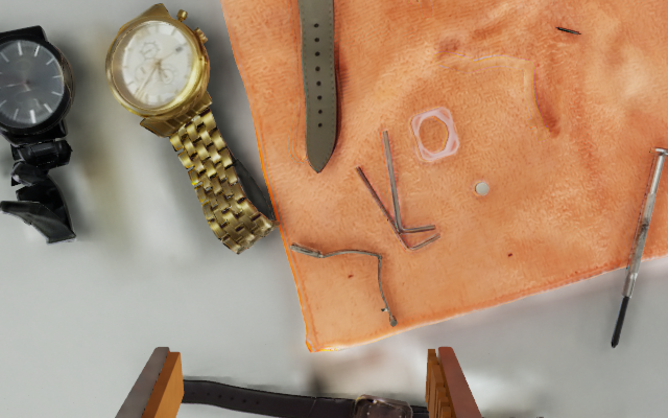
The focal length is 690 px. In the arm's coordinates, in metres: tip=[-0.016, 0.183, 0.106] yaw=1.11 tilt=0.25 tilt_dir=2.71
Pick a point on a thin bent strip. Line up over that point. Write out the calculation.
Thin bent strip: pixel (293, 246)
Spot straight below the gripper: (319, 273)
Offset right in the image ≈ -0.011 m
Offset up in the image ≈ 0.016 m
Image right, in the arm's axes = (cos(yaw), sin(yaw)) = (cos(1.11), sin(1.11)) = (0.445, 0.896)
Image up, in the arm's axes = (-sin(yaw), cos(yaw)) = (-0.896, 0.445)
Move = offset right × image right + offset up × image up = -0.011 × (0.445, 0.896) + 0.016 × (-0.896, 0.445) = (-0.019, -0.003) m
Target = tip + move = (-0.016, 0.183) + (-0.019, -0.003) = (-0.035, 0.180) m
Length of the move = √((-0.019)² + (-0.003)²) = 0.019 m
Lined up already (within 0.02 m)? 0.019 < 0.02, so yes
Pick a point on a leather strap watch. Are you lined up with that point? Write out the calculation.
Leather strap watch: pixel (318, 89)
Spot straight below the gripper: (319, 273)
Offset right in the image ≈ 0.001 m
Offset up in the image ≈ 0.089 m
Image right, in the arm's axes = (cos(yaw), sin(yaw)) = (cos(1.11), sin(1.11)) = (0.445, 0.896)
Image up, in the arm's axes = (-sin(yaw), cos(yaw)) = (-0.896, 0.445)
Move = offset right × image right + offset up × image up = 0.001 × (0.445, 0.896) + 0.089 × (-0.896, 0.445) = (-0.079, 0.041) m
Target = tip + move = (-0.016, 0.183) + (-0.079, 0.041) = (-0.095, 0.224) m
Length of the move = √((-0.079)² + 0.041²) = 0.089 m
Lined up (within 0.02 m)? 0.089 ≥ 0.02, so no
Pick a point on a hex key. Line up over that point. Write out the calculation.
Hex key: pixel (388, 163)
Spot straight below the gripper: (319, 273)
Offset right in the image ≈ 0.034 m
Offset up in the image ≈ 0.054 m
Image right, in the arm's axes = (cos(yaw), sin(yaw)) = (cos(1.11), sin(1.11)) = (0.445, 0.896)
Image up, in the arm's axes = (-sin(yaw), cos(yaw)) = (-0.896, 0.445)
Move = offset right × image right + offset up × image up = 0.034 × (0.445, 0.896) + 0.054 × (-0.896, 0.445) = (-0.033, 0.054) m
Target = tip + move = (-0.016, 0.183) + (-0.033, 0.054) = (-0.049, 0.237) m
Length of the move = √((-0.033)² + 0.054²) = 0.063 m
Lined up already (within 0.02 m)? 0.063 ≥ 0.02, so no
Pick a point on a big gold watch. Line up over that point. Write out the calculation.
Big gold watch: pixel (177, 98)
Spot straight below the gripper: (319, 273)
Offset right in the image ≈ -0.061 m
Offset up in the image ≈ 0.083 m
Image right, in the arm's axes = (cos(yaw), sin(yaw)) = (cos(1.11), sin(1.11)) = (0.445, 0.896)
Image up, in the arm's axes = (-sin(yaw), cos(yaw)) = (-0.896, 0.445)
Move = offset right × image right + offset up × image up = -0.061 × (0.445, 0.896) + 0.083 × (-0.896, 0.445) = (-0.102, -0.018) m
Target = tip + move = (-0.016, 0.183) + (-0.102, -0.018) = (-0.118, 0.165) m
Length of the move = √((-0.102)² + (-0.018)²) = 0.104 m
Lined up already (within 0.02 m)? 0.104 ≥ 0.02, so no
